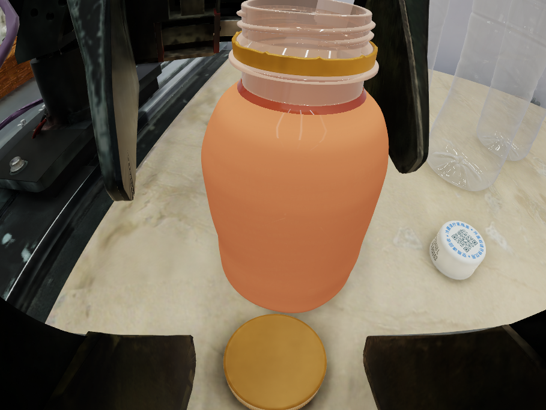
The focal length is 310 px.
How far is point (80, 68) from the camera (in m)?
0.179
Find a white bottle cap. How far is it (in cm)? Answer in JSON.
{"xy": [453, 245], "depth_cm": 13.7}
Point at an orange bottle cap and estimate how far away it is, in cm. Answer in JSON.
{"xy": [292, 352], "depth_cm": 11.0}
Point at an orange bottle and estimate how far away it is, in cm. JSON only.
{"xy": [275, 181], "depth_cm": 7.7}
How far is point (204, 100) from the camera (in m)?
0.267
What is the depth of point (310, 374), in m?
0.104
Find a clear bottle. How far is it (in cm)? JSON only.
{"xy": [509, 81], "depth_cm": 12.0}
